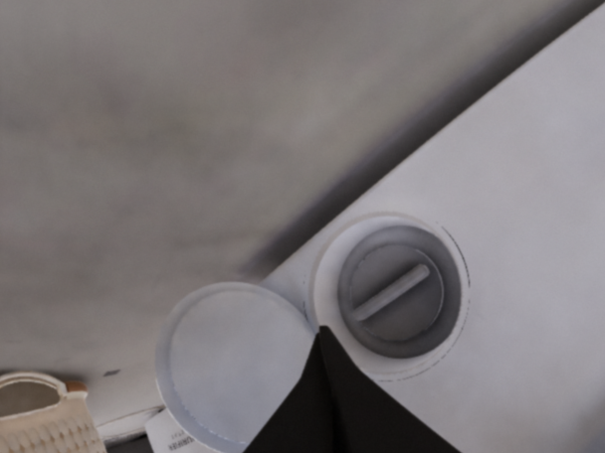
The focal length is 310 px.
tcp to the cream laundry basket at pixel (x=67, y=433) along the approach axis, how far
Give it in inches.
0.8 in
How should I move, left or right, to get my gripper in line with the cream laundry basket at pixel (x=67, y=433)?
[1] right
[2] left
[2] left
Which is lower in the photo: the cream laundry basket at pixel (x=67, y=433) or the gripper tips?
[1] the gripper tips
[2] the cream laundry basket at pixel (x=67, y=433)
[2] the cream laundry basket at pixel (x=67, y=433)
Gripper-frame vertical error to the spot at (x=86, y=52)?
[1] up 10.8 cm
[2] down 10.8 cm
[1] up 10.8 cm
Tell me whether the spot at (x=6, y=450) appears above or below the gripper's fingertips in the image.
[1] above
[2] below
[2] below
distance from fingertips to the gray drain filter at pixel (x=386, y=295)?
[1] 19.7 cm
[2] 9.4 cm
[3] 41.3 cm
[2] 9.4 cm
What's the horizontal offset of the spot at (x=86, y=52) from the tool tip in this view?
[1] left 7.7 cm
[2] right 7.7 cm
[1] left 7.7 cm
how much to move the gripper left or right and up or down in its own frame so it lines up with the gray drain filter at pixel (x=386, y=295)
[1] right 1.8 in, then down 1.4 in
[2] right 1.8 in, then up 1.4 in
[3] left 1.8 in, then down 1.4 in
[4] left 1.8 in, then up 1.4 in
[1] right 1.8 in, then down 1.4 in
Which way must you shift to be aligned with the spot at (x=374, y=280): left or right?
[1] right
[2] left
[1] right
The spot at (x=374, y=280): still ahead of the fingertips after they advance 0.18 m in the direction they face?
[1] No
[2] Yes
[1] No
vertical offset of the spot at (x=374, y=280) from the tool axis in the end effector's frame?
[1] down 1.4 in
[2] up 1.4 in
[1] down 1.4 in
